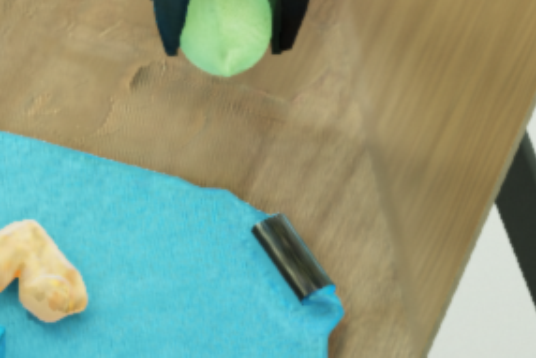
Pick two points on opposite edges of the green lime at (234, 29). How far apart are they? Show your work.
Physical size ~ 3.9 cm
Edge pixels: (184, 29), (271, 29)
Apparent size = 271 - 184 = 87 px
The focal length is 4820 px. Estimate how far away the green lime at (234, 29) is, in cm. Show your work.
Distance = focal length * physical size / apparent size = 4820 * 3.9 / 87 = 216.1 cm
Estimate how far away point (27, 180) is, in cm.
217.3
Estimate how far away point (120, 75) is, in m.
2.23
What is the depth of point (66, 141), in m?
2.19
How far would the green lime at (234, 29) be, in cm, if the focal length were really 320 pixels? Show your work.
Distance = focal length * physical size / apparent size = 320 * 3.9 / 87 = 14.3 cm
